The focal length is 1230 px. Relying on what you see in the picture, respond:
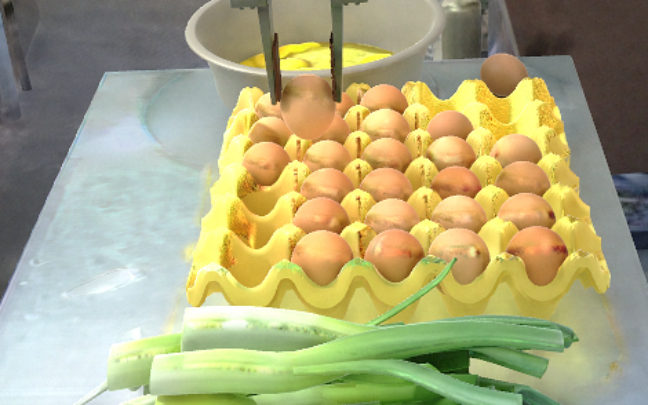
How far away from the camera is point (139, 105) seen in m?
1.243

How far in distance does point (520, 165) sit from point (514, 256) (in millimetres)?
117

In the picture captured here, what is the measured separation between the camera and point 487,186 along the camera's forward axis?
0.926 metres

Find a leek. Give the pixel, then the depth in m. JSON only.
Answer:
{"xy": [135, 372], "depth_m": 0.767}

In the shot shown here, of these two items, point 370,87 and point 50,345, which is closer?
point 50,345

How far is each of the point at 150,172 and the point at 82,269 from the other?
6.29 inches

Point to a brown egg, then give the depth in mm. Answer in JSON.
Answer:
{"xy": [313, 98], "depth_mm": 925}

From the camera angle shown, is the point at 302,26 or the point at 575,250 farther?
the point at 302,26

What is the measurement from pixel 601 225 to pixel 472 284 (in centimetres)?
19.4

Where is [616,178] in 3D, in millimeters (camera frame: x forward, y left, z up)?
(2503, -599, 49)

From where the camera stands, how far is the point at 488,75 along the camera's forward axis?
1.195 meters

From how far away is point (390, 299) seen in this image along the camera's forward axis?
858 mm

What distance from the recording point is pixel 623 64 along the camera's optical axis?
2484 millimetres

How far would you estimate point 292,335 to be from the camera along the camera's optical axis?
0.731 m

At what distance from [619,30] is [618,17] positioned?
0.030 m

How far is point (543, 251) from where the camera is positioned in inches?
33.21

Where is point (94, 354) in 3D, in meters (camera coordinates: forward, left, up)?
(0.887, 0.166, -0.110)

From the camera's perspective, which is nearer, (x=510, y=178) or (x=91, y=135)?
(x=510, y=178)

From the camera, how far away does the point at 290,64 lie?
1248mm
